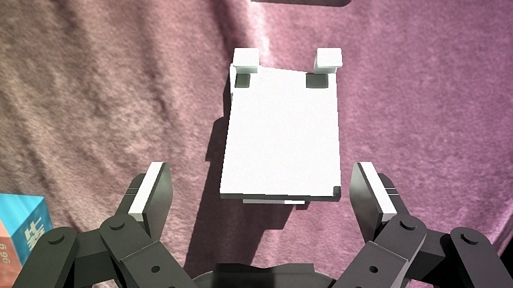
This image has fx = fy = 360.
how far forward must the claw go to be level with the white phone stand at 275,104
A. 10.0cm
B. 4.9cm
B. 4.9cm
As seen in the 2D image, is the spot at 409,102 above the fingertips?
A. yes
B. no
A. yes
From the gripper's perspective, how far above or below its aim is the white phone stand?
1.4cm up
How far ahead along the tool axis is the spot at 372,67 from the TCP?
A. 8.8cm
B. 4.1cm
A. 8.8cm
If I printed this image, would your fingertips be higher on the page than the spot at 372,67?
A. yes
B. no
B. no
